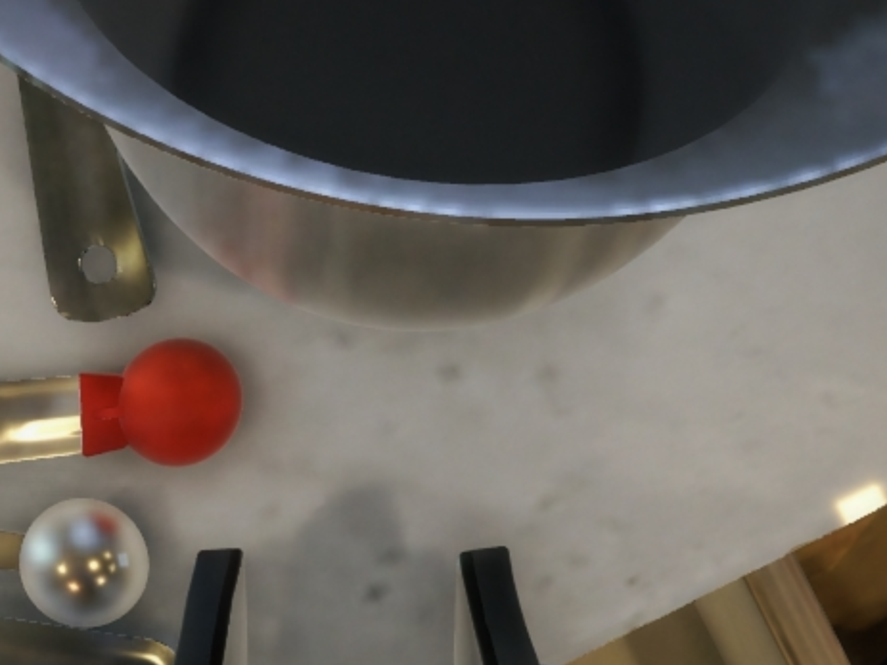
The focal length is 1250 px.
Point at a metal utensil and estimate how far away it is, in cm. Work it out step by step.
Pixel: (75, 198)
Opposite edges: (36, 202), (128, 187)
Apparent size = √((128 − 36)² + (202 − 187)²) = 93 px
Physical size ≈ 1.6 cm
Depth = focal length × physical size / apparent size = 1250 × 1.6 / 93 = 21.5 cm
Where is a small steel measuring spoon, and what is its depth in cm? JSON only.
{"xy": [85, 583], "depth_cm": 20.3}
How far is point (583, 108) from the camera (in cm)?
21.2
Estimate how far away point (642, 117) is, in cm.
20.6
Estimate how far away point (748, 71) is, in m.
0.156
